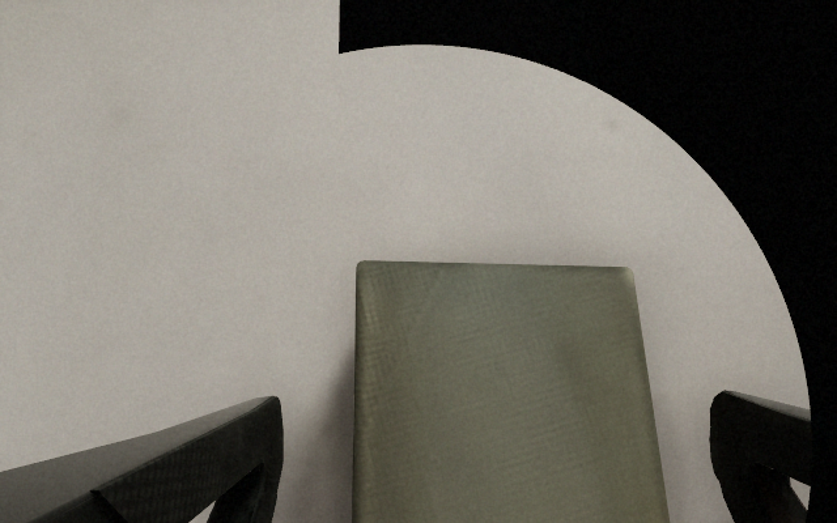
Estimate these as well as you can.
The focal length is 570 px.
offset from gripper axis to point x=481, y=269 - left 0.3 centimeters and up 2.9 centimeters
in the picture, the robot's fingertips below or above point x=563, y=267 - below
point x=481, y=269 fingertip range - 3.0 centimeters
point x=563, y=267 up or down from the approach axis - up
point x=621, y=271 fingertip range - 3.8 centimeters
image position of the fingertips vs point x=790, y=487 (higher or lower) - higher
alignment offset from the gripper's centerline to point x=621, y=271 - right 2.3 centimeters and up 2.9 centimeters
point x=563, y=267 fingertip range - 3.3 centimeters
